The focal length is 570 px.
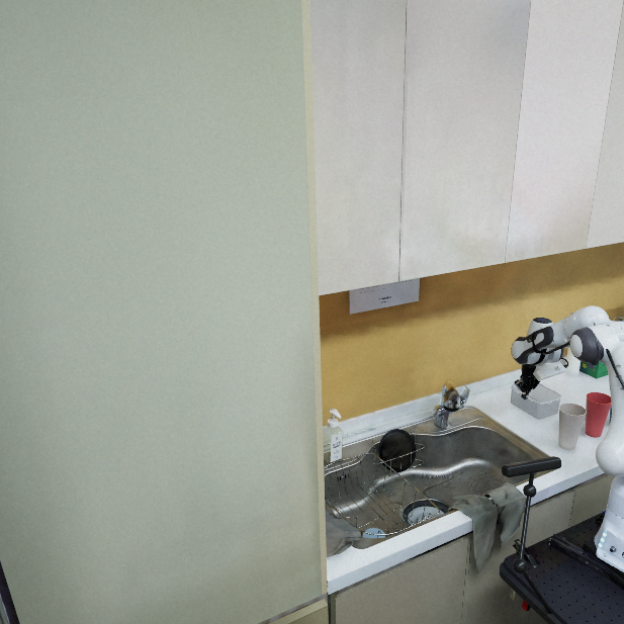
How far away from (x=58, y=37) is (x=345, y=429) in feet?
5.235

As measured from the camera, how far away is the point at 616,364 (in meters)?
1.524

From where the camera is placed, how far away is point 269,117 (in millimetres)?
1067

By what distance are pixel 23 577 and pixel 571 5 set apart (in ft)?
6.505

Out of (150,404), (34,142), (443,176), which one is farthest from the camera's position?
(443,176)

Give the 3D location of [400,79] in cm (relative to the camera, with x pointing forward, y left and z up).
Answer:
(148.4, -23.1, 59.2)

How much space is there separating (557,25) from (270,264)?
46.71 inches

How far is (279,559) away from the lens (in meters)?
1.393

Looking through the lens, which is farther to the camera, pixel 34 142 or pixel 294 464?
pixel 294 464

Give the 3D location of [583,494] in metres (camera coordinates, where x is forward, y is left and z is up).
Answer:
(1.938, -0.961, -0.646)

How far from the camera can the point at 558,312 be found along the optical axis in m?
2.509

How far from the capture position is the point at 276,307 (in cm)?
118.6

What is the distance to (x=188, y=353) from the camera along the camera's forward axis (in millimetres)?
1132

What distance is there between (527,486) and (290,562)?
65.8cm

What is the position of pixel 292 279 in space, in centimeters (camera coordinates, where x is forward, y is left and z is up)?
(118.3, 3.7, 6.4)

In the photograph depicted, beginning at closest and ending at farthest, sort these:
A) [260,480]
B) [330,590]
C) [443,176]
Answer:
[260,480], [330,590], [443,176]

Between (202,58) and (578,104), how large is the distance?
1303mm

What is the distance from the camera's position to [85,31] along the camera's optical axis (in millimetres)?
910

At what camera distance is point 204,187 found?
1053mm

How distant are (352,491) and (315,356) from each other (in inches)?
37.94

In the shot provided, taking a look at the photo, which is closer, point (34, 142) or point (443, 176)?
point (34, 142)

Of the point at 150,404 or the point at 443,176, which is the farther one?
the point at 443,176

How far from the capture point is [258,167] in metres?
1.085
